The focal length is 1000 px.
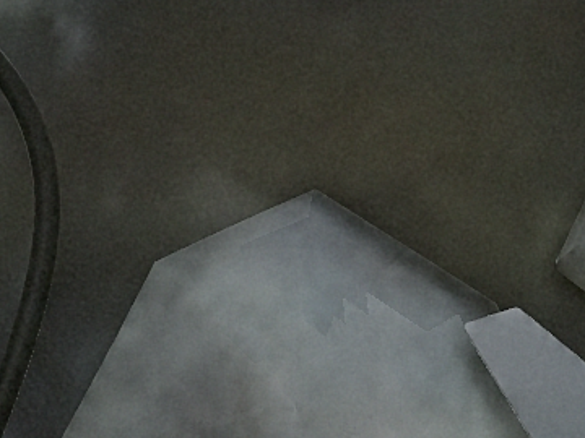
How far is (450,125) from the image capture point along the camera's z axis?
0.33m

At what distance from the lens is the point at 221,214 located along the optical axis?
331 millimetres

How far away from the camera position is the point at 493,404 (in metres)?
0.28

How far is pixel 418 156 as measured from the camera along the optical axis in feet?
1.08

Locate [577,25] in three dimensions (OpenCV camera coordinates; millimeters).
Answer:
(95, -65, 338)

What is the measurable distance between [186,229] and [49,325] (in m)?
0.05

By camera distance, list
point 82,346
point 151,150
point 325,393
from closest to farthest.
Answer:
1. point 325,393
2. point 82,346
3. point 151,150

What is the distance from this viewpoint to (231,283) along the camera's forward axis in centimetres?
28.8

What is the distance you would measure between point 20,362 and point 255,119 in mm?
112

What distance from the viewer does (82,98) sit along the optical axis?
0.35 m

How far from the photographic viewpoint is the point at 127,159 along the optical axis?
343 mm

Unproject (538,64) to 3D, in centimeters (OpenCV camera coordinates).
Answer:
(8.1, -5.1, 33.5)

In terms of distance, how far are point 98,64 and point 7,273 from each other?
0.08m

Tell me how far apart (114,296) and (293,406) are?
3.46 inches

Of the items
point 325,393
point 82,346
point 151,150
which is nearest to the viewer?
point 325,393

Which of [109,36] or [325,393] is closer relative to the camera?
[325,393]

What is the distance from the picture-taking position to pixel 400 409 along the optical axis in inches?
10.72

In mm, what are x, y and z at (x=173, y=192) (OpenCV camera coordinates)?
(-40, -9, 336)

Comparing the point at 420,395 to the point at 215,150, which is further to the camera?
the point at 215,150

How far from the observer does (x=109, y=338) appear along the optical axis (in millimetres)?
321

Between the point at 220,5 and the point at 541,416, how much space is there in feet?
0.60

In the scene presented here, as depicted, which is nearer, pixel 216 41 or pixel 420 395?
pixel 420 395

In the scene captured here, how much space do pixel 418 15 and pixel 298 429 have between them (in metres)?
0.16
